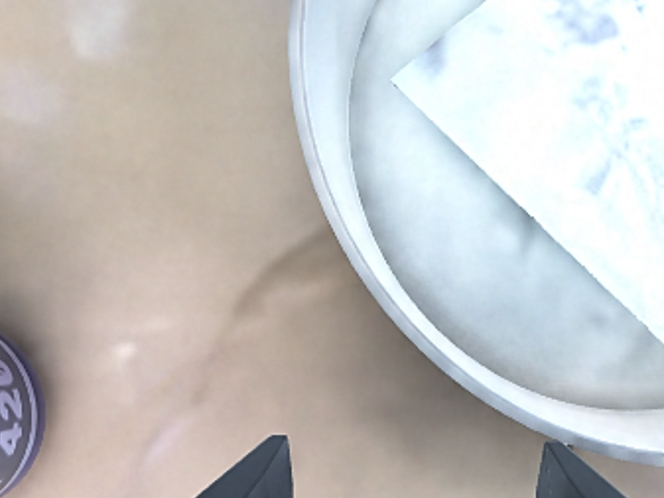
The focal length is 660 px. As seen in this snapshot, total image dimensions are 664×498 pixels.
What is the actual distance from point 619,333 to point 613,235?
0.03 meters

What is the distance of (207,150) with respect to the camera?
0.23 meters

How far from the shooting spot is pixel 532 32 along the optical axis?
20.0cm

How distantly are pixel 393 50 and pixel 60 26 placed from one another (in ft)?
0.35

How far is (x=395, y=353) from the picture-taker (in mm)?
211

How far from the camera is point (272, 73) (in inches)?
9.03

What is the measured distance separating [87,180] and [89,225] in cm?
1.4

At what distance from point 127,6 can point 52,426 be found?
136 mm

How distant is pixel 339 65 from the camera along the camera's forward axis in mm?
190

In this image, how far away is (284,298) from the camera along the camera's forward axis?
0.716 ft

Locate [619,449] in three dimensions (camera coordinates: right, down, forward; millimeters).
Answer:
(61, 42, 128)

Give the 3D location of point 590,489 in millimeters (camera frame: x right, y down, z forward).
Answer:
(36, 33, 84)

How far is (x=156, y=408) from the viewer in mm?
218

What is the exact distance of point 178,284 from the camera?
0.732 feet

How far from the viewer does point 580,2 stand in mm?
201

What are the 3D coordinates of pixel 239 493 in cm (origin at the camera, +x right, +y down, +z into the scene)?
(-1.2, 3.3, 8.6)
